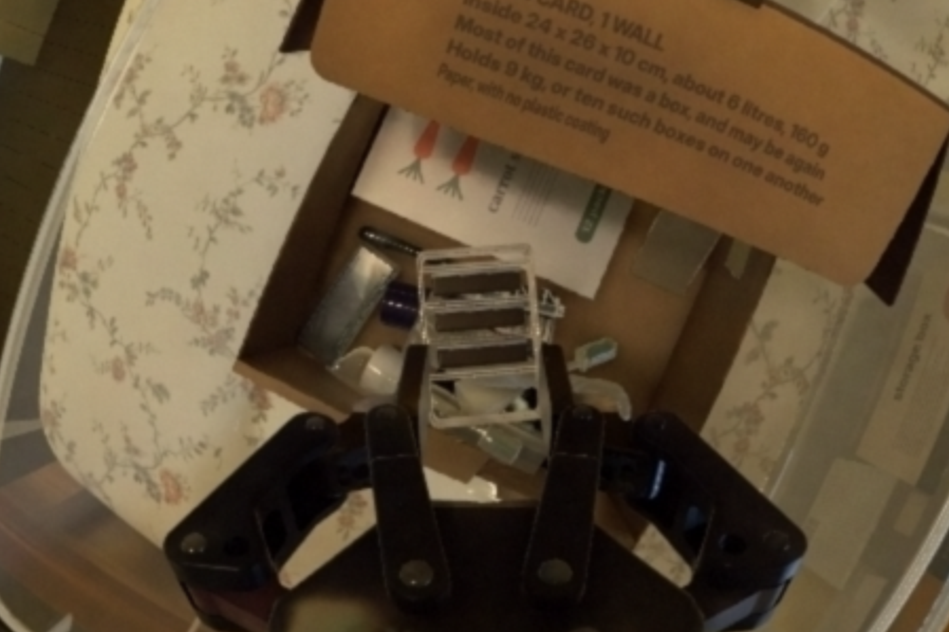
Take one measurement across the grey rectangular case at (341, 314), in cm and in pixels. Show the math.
Actual span ≈ 9.3 cm
Edge pixels: (314, 355), (382, 253)
Span in pixels = √((382 - 314)² + (355 - 253)²) = 123 px
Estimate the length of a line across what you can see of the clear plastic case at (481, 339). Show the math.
Actual span ≈ 6.0 cm
Edge pixels: (473, 247), (489, 424)
Span in pixels = √((489 - 473)² + (424 - 247)²) = 178 px
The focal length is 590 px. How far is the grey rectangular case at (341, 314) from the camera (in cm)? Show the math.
Distance = focal length × actual span / span in pixels = 590 × 9.3 / 123 = 44.6 cm
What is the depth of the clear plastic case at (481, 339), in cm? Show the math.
Distance = focal length × actual span / span in pixels = 590 × 6.0 / 178 = 19.9 cm
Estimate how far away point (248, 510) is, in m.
0.112
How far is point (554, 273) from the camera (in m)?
0.410
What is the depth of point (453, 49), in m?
0.226
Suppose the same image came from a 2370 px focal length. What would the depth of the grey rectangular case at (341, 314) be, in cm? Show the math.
Distance = focal length × actual span / span in pixels = 2370 × 9.3 / 123 = 179.2 cm
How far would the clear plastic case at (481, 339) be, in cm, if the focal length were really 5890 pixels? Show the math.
Distance = focal length × actual span / span in pixels = 5890 × 6.0 / 178 = 198.5 cm
